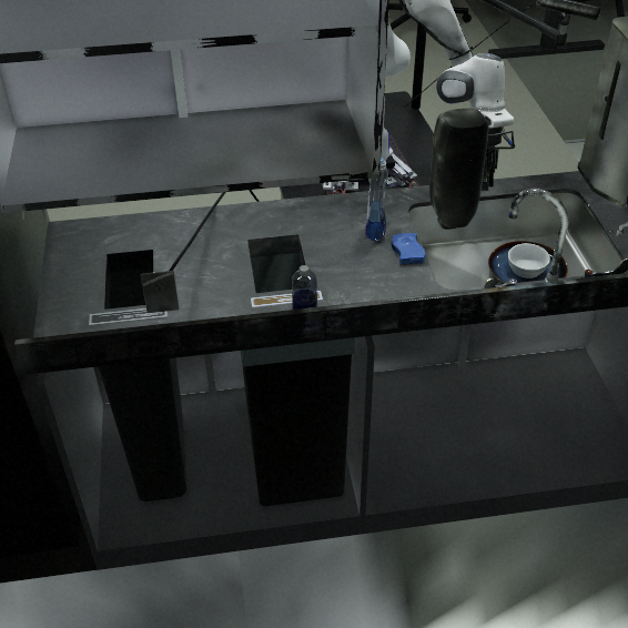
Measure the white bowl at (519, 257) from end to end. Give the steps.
Physical size ≈ 12.2 cm
Edge pixels: (508, 260), (550, 260)
Apparent size = 550 - 508 = 42 px
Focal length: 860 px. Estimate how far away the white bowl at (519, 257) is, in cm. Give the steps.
Distance from the camera = focal length * physical size / apparent size = 860 * 12.2 / 42 = 249.8 cm
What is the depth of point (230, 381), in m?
3.008
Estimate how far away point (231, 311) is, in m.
2.198
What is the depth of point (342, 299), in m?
2.227
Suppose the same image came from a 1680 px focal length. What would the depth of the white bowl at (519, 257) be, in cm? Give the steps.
Distance from the camera = focal length * physical size / apparent size = 1680 * 12.2 / 42 = 488.0 cm
